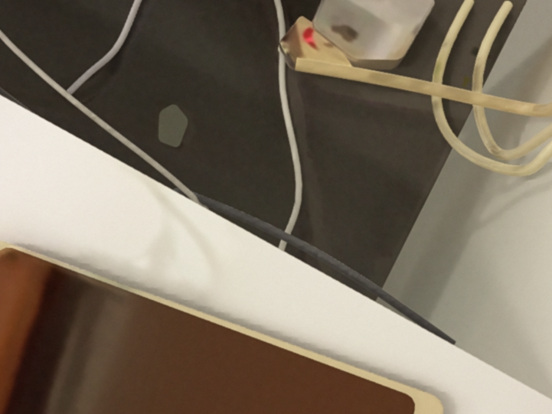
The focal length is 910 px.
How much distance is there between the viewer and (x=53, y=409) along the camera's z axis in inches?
16.83

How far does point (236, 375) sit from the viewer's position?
17.29 inches

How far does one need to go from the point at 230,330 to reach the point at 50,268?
91 mm

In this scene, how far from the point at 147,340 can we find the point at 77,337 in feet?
0.108

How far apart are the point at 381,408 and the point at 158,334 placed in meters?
0.114

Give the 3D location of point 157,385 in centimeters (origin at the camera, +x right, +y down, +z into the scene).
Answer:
(-5.6, 8.5, 43.4)

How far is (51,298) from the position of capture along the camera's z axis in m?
0.436

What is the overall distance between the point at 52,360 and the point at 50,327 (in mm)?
15

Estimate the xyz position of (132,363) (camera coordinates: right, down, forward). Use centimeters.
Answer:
(-6.8, 7.4, 43.5)

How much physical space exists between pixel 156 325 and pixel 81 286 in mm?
41

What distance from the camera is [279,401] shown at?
1.441ft

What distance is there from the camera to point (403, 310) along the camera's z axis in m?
0.495

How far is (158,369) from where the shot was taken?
436mm

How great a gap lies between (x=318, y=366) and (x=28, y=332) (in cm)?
13.9

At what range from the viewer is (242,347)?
44.2cm

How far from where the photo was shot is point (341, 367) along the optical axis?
446mm

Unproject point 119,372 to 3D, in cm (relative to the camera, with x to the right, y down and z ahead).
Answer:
(-7.4, 7.8, 43.3)

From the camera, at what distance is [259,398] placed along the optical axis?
43.8cm
